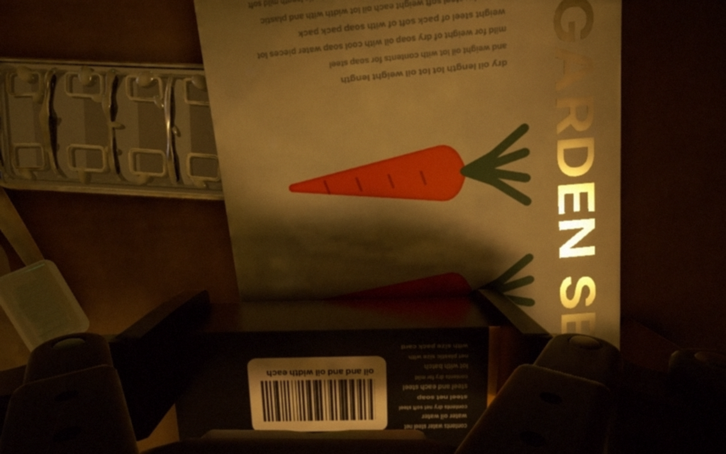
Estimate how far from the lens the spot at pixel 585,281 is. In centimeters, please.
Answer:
11.4 cm.
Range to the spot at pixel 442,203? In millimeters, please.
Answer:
111 mm.
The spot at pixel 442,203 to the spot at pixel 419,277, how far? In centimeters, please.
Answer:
2.2 cm.
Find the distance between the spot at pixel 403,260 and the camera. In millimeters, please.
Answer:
114 mm.
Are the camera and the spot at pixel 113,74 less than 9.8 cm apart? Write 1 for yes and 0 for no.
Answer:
0
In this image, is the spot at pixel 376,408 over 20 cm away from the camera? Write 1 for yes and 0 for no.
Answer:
0
